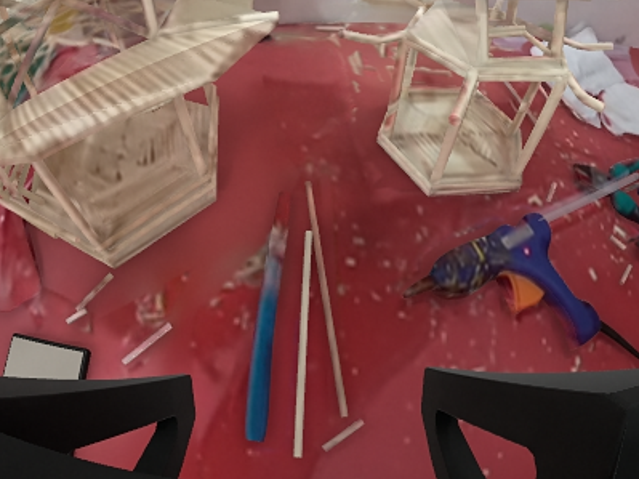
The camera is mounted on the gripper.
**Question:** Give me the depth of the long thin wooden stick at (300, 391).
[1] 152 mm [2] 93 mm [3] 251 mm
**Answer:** 3

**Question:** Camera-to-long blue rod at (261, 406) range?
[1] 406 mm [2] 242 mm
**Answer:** 2

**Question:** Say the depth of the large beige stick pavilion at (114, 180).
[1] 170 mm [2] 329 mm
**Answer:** 2

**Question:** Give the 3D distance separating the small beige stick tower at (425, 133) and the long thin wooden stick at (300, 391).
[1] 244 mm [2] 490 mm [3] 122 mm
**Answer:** 1

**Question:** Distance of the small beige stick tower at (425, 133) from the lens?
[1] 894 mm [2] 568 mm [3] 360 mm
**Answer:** 3

